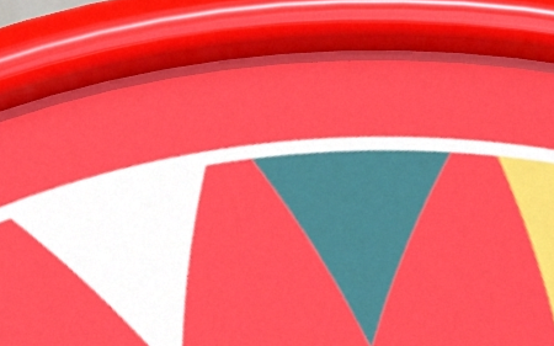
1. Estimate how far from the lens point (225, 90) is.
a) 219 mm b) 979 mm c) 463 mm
c
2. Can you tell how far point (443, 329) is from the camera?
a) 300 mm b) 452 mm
b
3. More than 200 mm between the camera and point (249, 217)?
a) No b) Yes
b
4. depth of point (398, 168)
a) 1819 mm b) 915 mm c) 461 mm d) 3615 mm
c
